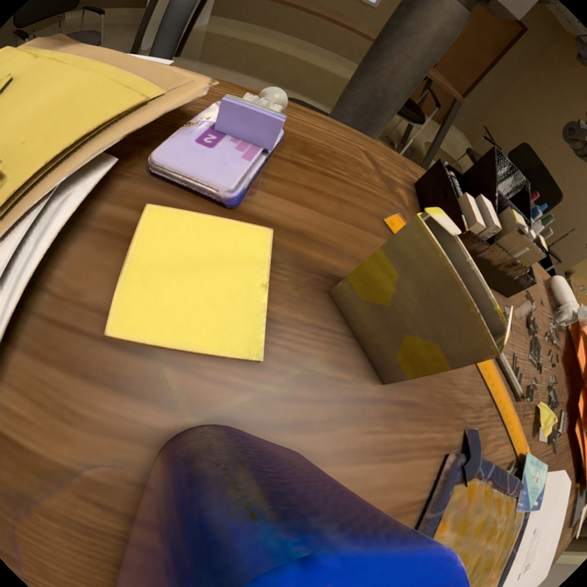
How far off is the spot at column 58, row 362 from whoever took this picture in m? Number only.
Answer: 0.092
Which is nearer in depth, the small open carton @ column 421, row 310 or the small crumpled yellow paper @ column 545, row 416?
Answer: small open carton
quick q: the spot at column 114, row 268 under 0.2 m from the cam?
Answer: Yes
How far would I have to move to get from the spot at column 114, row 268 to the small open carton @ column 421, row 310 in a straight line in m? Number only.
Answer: 0.151
